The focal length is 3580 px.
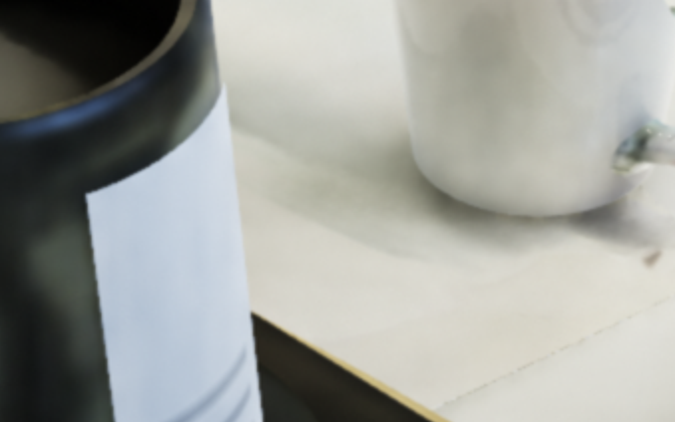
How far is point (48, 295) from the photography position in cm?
42.7

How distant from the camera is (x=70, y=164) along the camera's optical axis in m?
0.42

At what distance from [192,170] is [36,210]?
23mm

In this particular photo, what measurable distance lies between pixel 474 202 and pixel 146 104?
19.10 inches

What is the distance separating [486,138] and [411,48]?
2.9 cm

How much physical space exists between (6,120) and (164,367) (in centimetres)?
4.2

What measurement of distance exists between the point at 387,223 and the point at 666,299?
0.07m

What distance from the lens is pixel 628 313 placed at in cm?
87.2

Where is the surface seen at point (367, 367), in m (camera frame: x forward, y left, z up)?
(0.847, -0.007, -0.037)

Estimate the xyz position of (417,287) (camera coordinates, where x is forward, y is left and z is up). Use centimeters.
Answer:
(87.9, -2.0, -1.9)

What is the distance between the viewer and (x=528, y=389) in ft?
2.78

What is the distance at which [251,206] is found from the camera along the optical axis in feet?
2.97

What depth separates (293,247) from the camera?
2.916 ft

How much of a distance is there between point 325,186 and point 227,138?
0.47m

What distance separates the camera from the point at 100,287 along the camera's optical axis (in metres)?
0.43

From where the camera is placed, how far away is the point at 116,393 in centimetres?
43.7

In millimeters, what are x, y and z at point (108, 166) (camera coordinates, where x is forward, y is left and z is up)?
(423, 27, 5)

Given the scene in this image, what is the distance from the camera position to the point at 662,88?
0.90 meters
